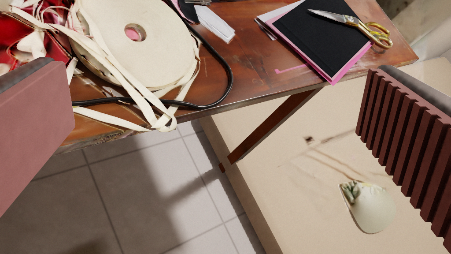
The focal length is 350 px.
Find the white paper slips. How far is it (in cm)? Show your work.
Position in the image: (212, 20)
Opposite edges: (194, 6), (231, 37)
Apparent size = sqrt((231 - 194)^2 + (37 - 6)^2) = 48 px
Real size ≈ 7.9 cm
Depth = focal length * real size / apparent size = 350 * 7.9 / 48 = 57.6 cm
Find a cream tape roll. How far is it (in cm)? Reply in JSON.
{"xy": [167, 31], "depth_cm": 51.5}
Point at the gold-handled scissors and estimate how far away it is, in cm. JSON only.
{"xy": [357, 24], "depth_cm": 76.3}
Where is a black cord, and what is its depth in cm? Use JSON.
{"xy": [230, 85], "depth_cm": 53.0}
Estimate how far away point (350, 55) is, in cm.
71.0
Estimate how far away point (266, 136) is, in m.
1.28
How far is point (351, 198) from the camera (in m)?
1.58
